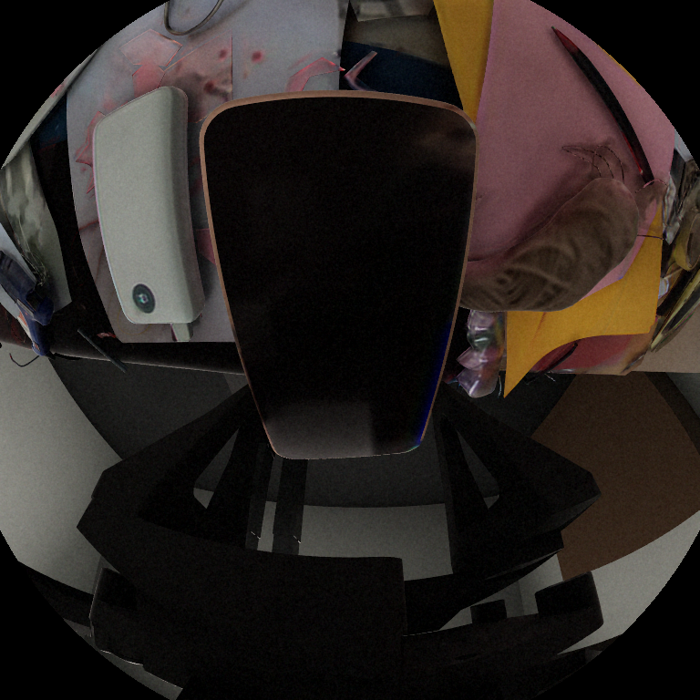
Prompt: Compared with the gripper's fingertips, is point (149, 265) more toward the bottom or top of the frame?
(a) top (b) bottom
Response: a

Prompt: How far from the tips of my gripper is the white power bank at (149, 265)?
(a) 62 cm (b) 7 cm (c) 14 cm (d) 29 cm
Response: c

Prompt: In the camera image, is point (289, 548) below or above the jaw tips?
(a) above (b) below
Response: b

